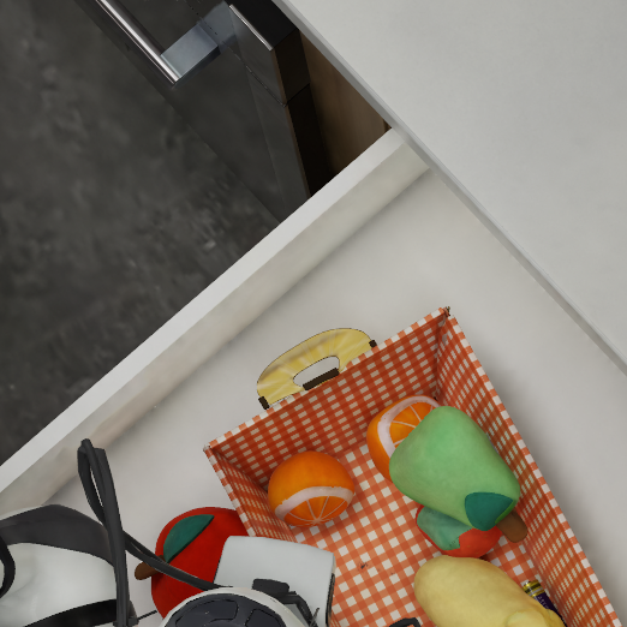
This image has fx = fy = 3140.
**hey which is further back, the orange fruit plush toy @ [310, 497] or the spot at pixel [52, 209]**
The spot at pixel [52, 209]

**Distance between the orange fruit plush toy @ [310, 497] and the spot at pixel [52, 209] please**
0.9 m

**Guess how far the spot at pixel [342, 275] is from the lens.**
2.1 m

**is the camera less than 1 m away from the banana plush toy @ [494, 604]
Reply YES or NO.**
NO

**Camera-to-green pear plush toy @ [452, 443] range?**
2.0 m

